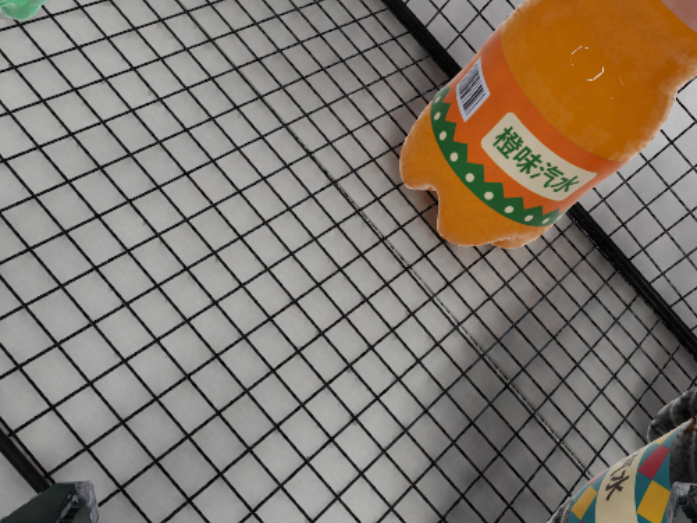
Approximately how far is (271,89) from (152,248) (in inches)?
3.69

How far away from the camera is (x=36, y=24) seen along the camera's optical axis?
0.337 meters

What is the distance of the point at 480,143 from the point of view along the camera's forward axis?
1.169 feet

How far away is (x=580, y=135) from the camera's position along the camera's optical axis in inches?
13.37

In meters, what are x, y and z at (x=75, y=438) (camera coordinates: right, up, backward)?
(-0.064, -0.042, -0.266)

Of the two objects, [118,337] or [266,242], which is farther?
[266,242]

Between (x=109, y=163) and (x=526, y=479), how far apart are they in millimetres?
157

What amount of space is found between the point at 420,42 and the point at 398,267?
0.124 metres

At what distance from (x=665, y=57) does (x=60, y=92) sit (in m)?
0.173

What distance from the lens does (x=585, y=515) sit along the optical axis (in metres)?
0.243

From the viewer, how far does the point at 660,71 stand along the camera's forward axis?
32.9 cm

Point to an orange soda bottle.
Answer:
[643,34]

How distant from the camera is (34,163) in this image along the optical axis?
1.005 feet

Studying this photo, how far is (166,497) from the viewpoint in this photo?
271 millimetres

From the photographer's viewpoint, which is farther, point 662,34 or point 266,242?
point 266,242

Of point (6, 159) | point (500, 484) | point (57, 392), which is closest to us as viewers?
point (57, 392)

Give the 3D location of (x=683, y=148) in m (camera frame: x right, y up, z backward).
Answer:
(0.163, 0.055, -0.546)

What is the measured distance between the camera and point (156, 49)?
362mm
